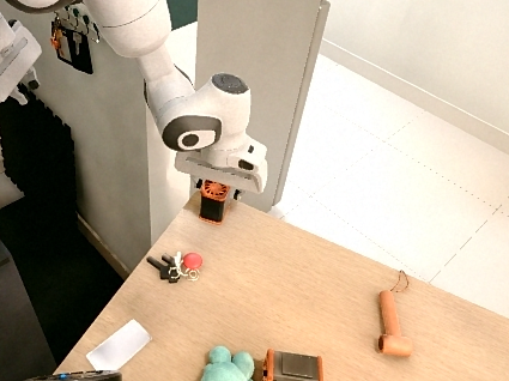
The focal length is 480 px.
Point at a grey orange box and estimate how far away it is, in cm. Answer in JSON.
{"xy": [297, 380], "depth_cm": 79.0}
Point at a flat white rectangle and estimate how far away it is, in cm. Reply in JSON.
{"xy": [114, 345], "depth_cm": 89.1}
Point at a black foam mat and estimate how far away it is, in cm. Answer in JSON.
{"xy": [25, 159], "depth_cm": 195.8}
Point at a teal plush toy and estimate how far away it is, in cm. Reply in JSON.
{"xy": [228, 379], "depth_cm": 81.3}
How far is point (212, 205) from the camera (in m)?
1.06
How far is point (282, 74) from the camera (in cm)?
150.6
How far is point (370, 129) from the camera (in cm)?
256.1
